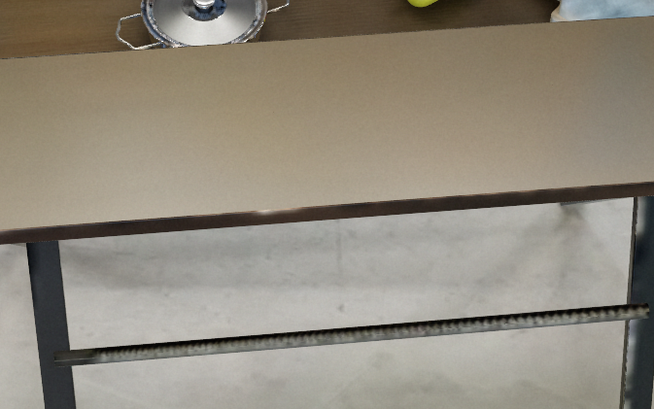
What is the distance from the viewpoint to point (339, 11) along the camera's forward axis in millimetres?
1477

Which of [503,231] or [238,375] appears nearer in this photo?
[238,375]

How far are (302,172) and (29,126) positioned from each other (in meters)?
0.188

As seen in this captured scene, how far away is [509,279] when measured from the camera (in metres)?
2.177

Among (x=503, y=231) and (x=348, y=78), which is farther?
(x=503, y=231)

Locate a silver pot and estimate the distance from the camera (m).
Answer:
(156,44), 1.416 m

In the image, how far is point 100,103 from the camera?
48.76 inches

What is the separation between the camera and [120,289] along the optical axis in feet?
7.054

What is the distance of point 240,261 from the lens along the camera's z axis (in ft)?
7.154

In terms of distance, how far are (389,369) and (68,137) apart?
0.938 m

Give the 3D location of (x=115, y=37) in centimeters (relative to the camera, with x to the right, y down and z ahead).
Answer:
(-16.9, -13.4, 145.0)

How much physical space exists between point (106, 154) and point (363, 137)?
0.174m

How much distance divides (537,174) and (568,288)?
97.3cm

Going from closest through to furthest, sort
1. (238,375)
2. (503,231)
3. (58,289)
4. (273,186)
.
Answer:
(273,186) → (58,289) → (238,375) → (503,231)

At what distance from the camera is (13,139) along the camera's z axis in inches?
47.90

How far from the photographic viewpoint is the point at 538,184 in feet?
3.978

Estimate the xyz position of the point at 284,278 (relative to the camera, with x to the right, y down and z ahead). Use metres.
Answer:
(-0.051, 0.088, 2.168)

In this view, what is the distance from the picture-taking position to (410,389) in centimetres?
207.9
